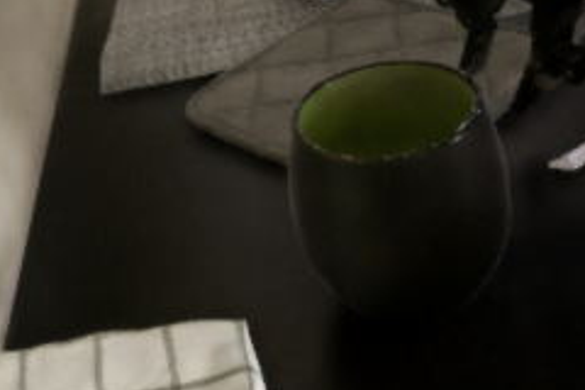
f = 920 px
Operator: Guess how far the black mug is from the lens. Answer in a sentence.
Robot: The camera is 38.8 centimeters from the black mug.
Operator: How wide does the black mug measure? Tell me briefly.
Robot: Close to 10.0 centimeters.
